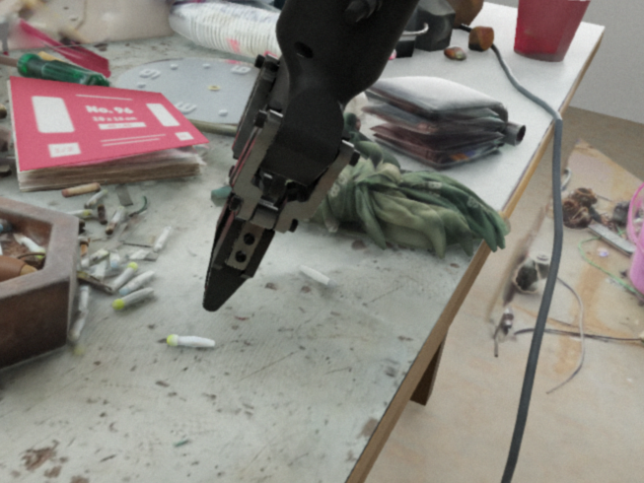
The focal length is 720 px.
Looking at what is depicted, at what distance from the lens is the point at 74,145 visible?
540 millimetres

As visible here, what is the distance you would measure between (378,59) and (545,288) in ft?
1.321

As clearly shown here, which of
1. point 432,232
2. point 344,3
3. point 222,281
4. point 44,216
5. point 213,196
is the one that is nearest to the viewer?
point 344,3

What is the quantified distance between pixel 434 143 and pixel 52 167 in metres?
0.311

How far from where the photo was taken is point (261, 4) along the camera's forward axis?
945 mm

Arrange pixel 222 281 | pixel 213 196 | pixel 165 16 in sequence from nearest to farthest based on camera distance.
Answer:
pixel 222 281 → pixel 213 196 → pixel 165 16

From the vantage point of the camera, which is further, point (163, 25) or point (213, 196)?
point (163, 25)

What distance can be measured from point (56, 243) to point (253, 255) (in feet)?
0.368

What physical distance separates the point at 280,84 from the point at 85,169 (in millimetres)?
258

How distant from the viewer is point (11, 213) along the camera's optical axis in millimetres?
393

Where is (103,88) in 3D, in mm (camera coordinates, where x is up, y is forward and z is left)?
(137, 642, 196)

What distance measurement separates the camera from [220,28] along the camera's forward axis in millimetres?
814

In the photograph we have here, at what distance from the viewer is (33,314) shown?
1.126 ft

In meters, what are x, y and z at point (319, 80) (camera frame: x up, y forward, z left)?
(0.063, 0.284, 0.001)

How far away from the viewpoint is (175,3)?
0.847 meters

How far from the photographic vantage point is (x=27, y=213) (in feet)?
1.286

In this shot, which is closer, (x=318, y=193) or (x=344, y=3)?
(x=344, y=3)

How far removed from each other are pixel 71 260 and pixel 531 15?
788mm

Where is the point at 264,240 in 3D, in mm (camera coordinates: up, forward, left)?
(1, 326, 26)

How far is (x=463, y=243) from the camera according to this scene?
1.592 ft

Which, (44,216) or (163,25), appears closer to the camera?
(44,216)

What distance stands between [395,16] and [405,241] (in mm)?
231

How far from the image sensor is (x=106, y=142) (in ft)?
1.782
